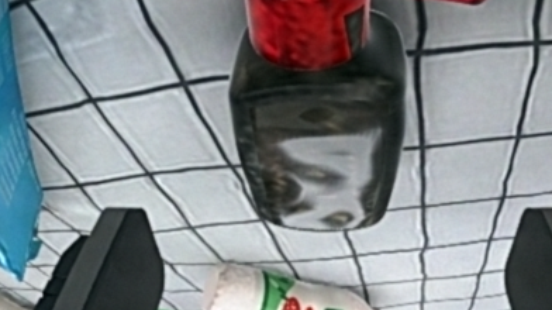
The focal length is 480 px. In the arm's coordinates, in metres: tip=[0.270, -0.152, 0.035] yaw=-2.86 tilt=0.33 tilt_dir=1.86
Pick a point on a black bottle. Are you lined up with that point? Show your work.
Black bottle: pixel (331, 117)
Where the gripper would land: (334, 85)
Offset right in the image ~ -0.001 m
Offset up in the image ~ -0.011 m
Image right, in the arm's axes = (cos(yaw), sin(yaw)) = (cos(-2.86), sin(-2.86)) = (-0.961, -0.278)
Image up, in the arm's axes = (-sin(yaw), cos(yaw)) = (0.278, -0.961)
Move = offset right * image right + offset up * image up = -0.001 * (-0.961, -0.278) + (-0.011) * (0.278, -0.961) = (-0.002, 0.011) m
New position = tip + move = (0.270, -0.152) + (-0.002, 0.011) = (0.268, -0.141) m
Length of the move = sqrt((-0.002)**2 + 0.011**2) = 0.011 m
Lined up (within 0.02 m)? 0.011 < 0.02, so yes
